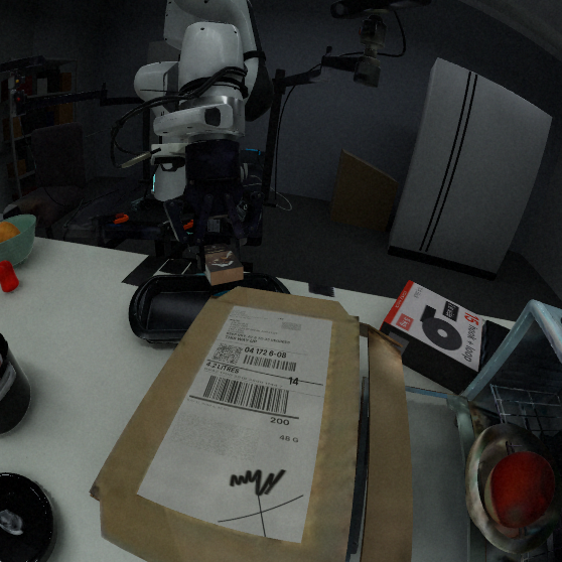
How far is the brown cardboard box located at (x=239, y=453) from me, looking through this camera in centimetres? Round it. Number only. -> 16
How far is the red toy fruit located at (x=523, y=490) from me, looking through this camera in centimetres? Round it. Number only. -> 13
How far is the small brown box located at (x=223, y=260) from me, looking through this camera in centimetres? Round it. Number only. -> 39
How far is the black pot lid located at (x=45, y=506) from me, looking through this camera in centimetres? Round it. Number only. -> 14
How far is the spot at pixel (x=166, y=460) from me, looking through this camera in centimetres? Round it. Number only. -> 15
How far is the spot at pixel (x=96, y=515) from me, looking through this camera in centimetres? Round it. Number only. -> 17
